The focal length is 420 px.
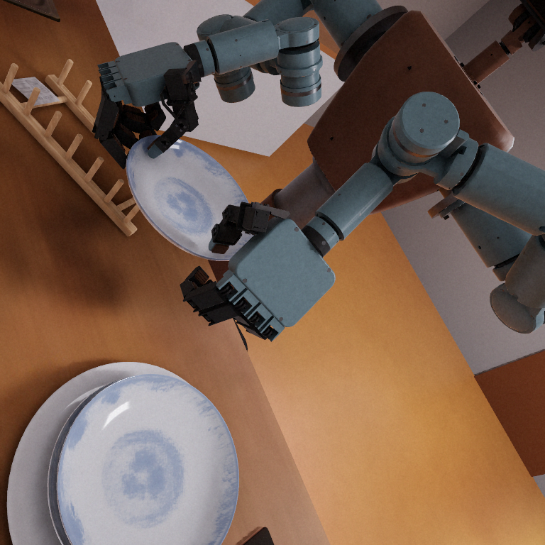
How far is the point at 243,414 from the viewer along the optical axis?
0.621 meters

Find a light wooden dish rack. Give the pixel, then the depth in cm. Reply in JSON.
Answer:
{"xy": [35, 97], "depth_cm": 58.2}

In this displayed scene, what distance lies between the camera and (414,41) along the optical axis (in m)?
0.690

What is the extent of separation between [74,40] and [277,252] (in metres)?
0.645

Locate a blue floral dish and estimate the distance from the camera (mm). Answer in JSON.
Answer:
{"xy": [111, 482], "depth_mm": 426}

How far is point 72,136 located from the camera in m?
0.662

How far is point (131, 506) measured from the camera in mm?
427

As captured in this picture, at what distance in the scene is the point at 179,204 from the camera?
58.3 cm

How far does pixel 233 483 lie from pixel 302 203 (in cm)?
57.9

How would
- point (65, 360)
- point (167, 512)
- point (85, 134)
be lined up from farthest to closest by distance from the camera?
point (85, 134)
point (65, 360)
point (167, 512)

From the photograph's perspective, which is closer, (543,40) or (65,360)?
(65,360)

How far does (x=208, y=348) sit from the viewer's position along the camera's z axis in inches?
25.12

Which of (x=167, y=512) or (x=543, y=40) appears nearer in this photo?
(x=167, y=512)

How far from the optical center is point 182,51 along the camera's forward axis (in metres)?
0.549

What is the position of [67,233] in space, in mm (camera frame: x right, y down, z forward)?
(-279, -54, 570)

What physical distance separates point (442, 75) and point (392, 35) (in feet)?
0.390

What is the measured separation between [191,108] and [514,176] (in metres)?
0.378

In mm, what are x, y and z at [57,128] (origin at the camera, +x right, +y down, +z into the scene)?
(-335, -225, 650)

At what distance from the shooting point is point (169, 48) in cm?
56.2
